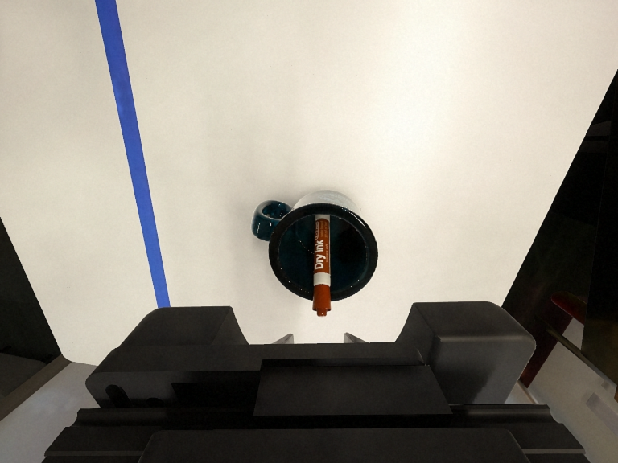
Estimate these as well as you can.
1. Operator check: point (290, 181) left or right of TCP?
Left
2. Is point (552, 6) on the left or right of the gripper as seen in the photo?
Right
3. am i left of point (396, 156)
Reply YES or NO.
YES
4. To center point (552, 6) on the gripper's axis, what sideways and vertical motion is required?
Right by 209 mm, up by 228 mm
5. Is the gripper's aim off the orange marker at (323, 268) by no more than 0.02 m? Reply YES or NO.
YES
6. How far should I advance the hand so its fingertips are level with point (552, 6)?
Roughly 161 mm
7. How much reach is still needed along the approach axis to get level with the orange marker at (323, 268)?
Roughly 82 mm
